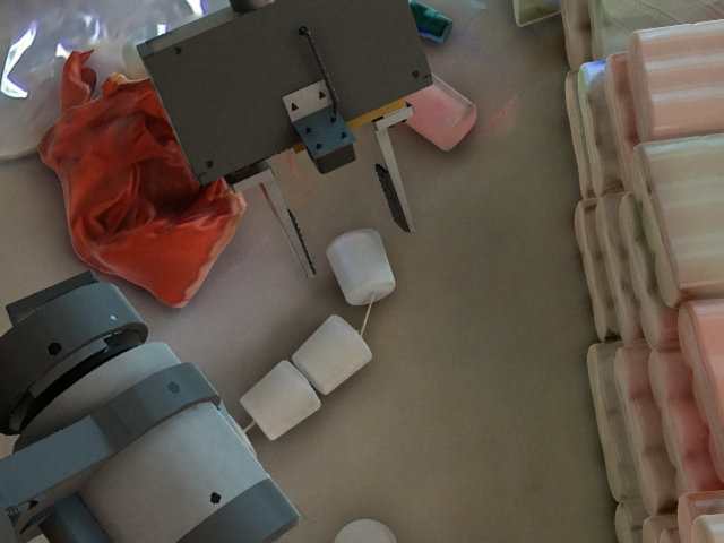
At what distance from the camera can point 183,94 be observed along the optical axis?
62.4cm

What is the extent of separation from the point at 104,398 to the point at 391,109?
383 millimetres

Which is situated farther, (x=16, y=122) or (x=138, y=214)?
(x=16, y=122)

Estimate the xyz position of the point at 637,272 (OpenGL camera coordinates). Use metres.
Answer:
(0.162, 0.000, -0.638)

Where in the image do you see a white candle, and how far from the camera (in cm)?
(365,258), 70.2 cm

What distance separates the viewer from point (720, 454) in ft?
1.828

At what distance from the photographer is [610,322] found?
0.681 metres

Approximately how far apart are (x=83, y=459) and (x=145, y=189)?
439mm

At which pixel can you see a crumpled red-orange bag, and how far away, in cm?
[154, 241], 69.9 cm

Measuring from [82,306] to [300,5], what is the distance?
0.335 meters

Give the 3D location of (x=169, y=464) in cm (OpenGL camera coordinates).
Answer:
(-5.7, -5.7, -32.1)

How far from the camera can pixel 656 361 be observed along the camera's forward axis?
608mm

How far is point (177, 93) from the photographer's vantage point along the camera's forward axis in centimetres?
62.2

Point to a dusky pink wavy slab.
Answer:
(652, 470)

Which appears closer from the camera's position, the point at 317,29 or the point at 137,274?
the point at 317,29

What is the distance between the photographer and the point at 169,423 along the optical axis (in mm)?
328

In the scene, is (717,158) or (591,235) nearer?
(717,158)

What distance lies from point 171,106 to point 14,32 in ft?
0.871

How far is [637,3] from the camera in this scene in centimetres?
73.8

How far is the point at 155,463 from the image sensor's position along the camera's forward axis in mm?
321
